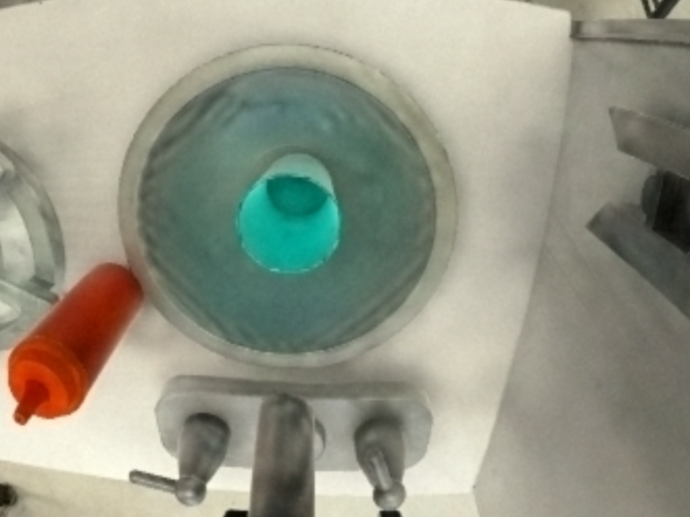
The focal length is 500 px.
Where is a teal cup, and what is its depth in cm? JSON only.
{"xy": [282, 209], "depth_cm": 29.1}
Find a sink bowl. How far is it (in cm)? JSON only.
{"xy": [209, 269], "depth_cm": 28.0}
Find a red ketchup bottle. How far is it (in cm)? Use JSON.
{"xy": [57, 355], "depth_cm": 16.6}
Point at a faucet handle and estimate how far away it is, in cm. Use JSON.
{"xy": [388, 451], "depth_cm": 25.0}
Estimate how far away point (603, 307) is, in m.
0.18
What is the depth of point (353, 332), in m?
0.26
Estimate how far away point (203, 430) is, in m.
0.26
